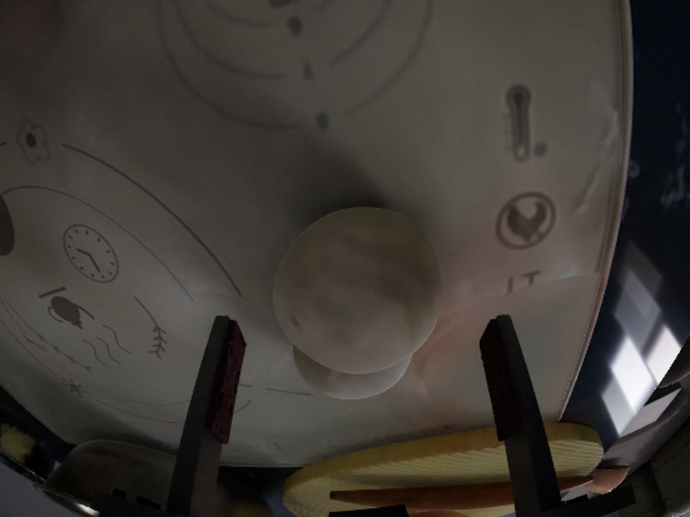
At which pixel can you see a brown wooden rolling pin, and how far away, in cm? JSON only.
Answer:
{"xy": [427, 500], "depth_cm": 28.3}

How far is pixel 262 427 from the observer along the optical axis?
0.880 feet

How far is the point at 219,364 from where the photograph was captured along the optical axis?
0.107m

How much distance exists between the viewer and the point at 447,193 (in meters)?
0.142

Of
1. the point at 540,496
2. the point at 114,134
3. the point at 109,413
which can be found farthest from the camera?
the point at 109,413

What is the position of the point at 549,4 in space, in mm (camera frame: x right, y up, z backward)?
(73, 92, -93)

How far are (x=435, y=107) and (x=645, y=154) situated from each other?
111mm

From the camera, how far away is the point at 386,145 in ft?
0.431

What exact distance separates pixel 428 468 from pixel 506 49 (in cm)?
31.1

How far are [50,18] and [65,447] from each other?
2.046 feet

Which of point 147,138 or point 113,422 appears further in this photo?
point 113,422

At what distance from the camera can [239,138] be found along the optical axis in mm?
130

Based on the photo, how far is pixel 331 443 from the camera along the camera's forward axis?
11.09 inches

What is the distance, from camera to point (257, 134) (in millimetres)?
130

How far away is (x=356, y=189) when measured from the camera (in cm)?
14.3

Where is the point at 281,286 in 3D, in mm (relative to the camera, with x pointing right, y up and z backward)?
(-23, -10, -128)

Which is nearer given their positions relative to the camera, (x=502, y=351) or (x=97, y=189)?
(x=502, y=351)

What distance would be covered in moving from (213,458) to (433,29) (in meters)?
0.157
